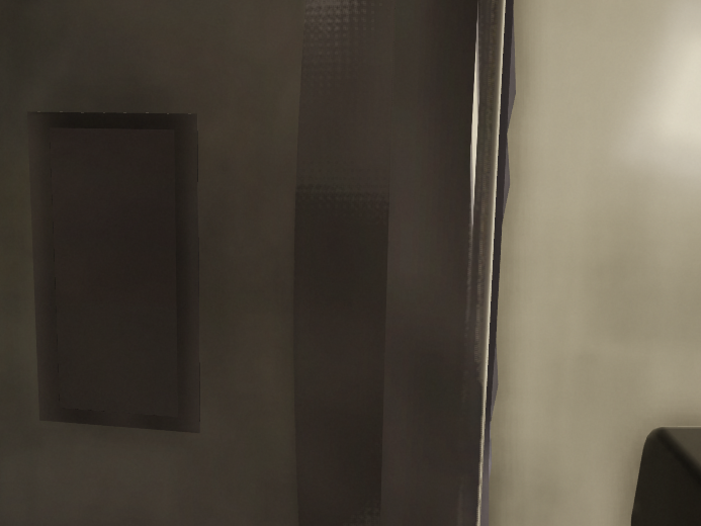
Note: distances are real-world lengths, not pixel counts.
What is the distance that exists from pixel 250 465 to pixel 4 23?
0.107 feet

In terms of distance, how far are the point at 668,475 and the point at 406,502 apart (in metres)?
0.02

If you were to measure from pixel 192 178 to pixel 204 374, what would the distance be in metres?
0.01

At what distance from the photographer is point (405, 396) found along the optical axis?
0.06 meters

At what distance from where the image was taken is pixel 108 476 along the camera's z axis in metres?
0.07

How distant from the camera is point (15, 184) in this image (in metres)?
0.06

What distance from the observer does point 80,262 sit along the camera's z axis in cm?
6.4

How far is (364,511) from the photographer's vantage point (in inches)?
2.49

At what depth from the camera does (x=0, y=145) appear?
6.3 cm

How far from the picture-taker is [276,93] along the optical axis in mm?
60

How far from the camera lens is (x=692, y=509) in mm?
64

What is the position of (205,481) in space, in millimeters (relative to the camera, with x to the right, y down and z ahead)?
(-10, 15, 65)

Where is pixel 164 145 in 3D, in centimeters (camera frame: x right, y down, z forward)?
(-1.2, -0.7, 6.2)

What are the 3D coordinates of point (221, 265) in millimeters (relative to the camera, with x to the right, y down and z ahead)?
(-8, 0, 63)

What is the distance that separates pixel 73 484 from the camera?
67 millimetres

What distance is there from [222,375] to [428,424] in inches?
0.54

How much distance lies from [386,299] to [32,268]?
0.02 m
